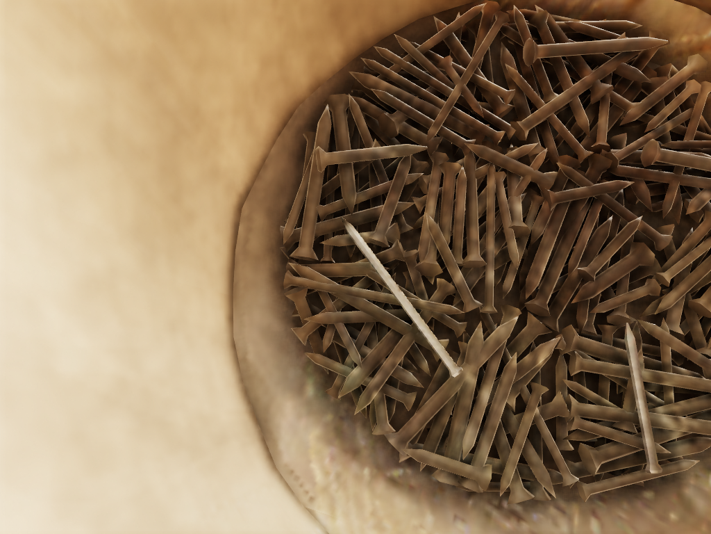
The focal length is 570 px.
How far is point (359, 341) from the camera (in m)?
0.147
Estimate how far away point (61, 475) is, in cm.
8.4
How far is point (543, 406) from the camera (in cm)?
14.3
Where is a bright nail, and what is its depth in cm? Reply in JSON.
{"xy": [635, 368], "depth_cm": 13.7}
